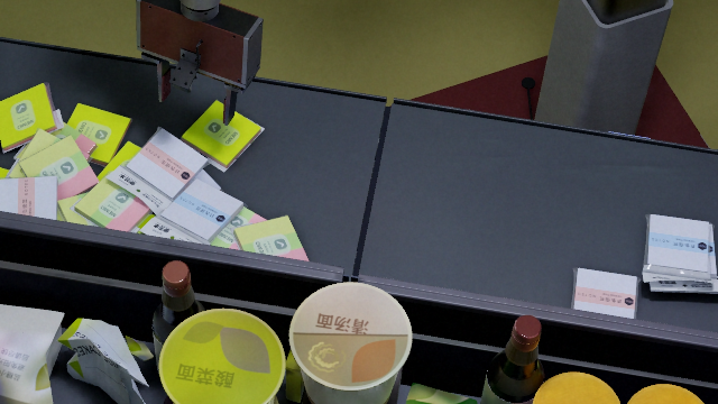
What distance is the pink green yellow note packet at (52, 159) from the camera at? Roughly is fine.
2.3 meters
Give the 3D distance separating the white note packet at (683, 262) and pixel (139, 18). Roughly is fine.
0.8 meters
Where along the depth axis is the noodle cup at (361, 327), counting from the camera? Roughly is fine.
2.0 meters
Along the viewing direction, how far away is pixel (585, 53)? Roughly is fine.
3.0 meters
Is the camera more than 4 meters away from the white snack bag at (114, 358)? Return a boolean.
false
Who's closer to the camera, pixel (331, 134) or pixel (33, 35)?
pixel (331, 134)
